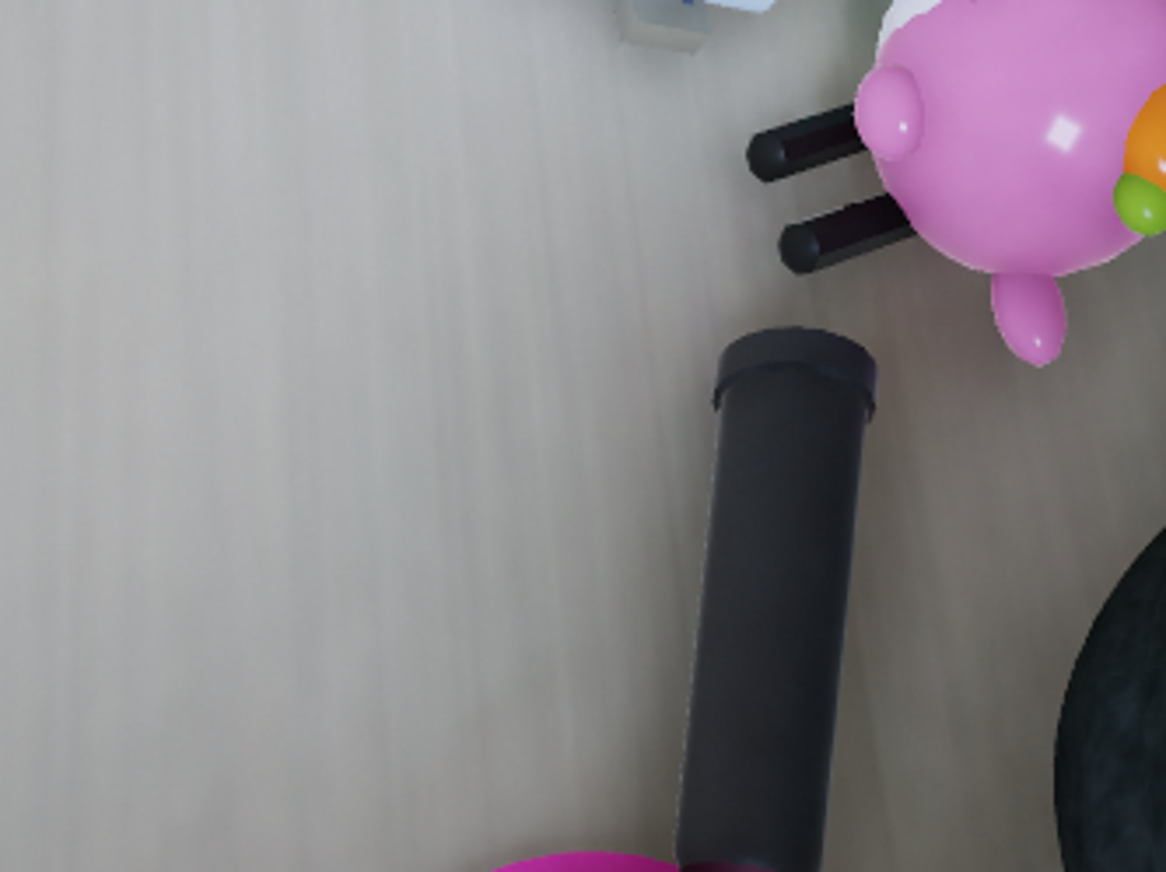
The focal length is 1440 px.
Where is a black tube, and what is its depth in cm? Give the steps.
Pixel: (733, 803)
Edge pixels: (700, 603), (846, 620)
Apparent size = √((846 − 700)² + (620 − 603)²) = 147 px
Actual size ≈ 1.6 cm
Depth = focal length × actual size ÷ apparent size = 1440 × 1.6 ÷ 147 = 15.7 cm
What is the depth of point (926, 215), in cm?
19.6
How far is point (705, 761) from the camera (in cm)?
15.7
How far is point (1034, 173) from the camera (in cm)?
18.2
